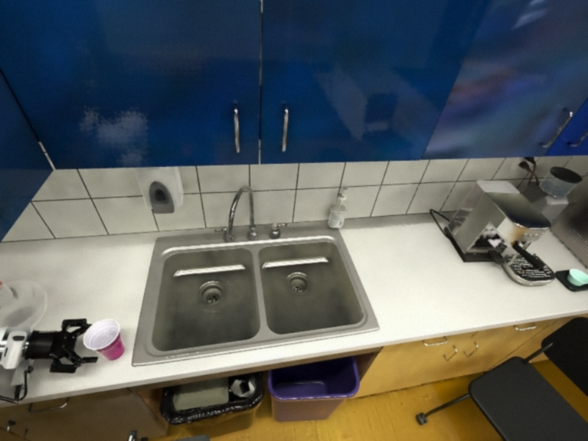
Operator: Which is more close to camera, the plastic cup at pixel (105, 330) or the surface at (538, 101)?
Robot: surface at (538, 101)
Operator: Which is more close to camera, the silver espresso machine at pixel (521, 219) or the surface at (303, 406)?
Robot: silver espresso machine at pixel (521, 219)
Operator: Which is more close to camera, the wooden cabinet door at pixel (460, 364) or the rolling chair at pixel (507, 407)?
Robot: rolling chair
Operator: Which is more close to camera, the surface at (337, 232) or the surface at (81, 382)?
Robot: surface at (81, 382)
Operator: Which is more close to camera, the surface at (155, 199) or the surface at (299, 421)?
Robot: surface at (155, 199)
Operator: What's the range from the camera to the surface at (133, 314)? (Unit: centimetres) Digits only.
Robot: 102.3
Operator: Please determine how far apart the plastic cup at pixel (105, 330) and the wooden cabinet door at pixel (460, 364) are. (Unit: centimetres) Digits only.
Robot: 163.4
